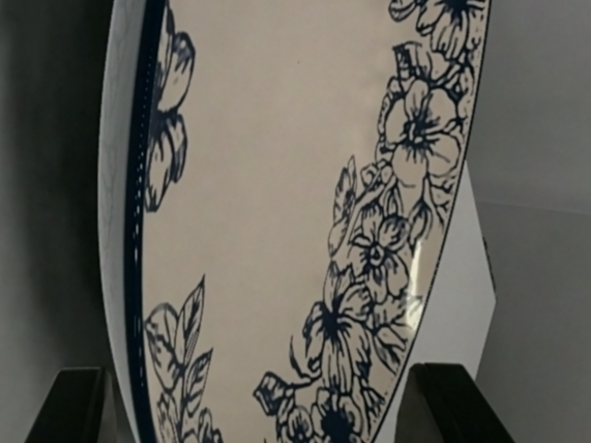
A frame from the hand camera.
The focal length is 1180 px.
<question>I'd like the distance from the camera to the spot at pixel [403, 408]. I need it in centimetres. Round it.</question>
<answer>13 cm.</answer>
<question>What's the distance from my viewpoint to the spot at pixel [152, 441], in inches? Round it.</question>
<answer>7 in.</answer>
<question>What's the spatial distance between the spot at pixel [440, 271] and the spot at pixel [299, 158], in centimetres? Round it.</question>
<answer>24 cm.</answer>
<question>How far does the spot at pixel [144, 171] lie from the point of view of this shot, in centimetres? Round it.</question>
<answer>16 cm.</answer>
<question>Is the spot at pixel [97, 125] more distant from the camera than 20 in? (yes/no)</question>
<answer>No.</answer>
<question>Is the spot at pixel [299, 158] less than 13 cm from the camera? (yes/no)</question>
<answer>No.</answer>
